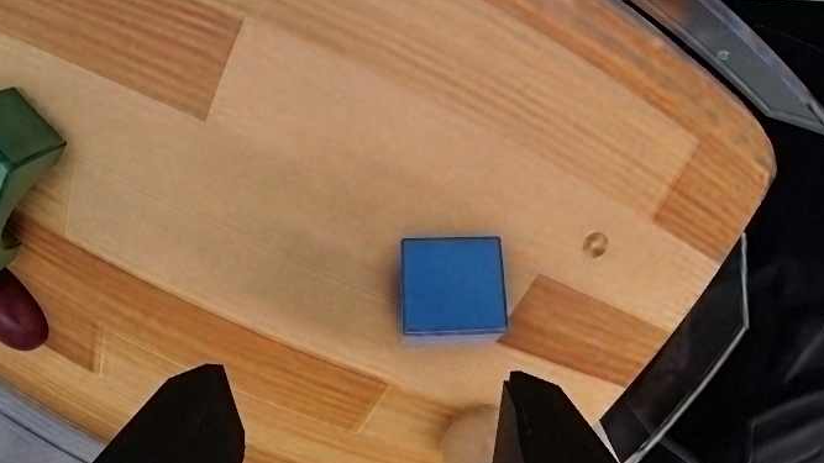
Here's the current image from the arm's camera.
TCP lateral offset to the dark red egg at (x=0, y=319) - Left by 14.4 centimeters.
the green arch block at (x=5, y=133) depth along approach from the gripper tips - 3.8 centimeters.
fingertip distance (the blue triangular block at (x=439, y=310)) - 4.6 centimeters.
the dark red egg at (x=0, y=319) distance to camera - 13.6 centimeters.
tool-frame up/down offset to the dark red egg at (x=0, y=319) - Down by 2.1 centimeters.
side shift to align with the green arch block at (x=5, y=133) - Left by 10.4 centimeters.
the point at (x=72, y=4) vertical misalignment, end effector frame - Up by 8.4 centimeters.
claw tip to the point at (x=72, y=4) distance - 13.6 centimeters.
